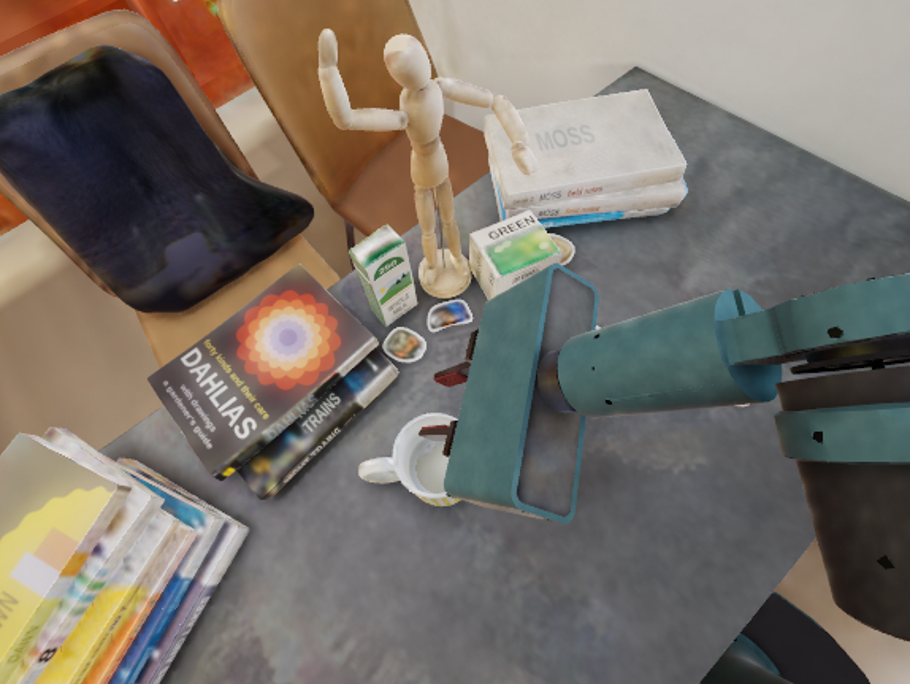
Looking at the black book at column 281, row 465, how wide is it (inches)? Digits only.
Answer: 1.8
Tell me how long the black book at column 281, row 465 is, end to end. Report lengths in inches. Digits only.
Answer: 8.2
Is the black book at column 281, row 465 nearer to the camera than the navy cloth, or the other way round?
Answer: black book
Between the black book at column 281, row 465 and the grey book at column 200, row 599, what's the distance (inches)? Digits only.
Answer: 5.8
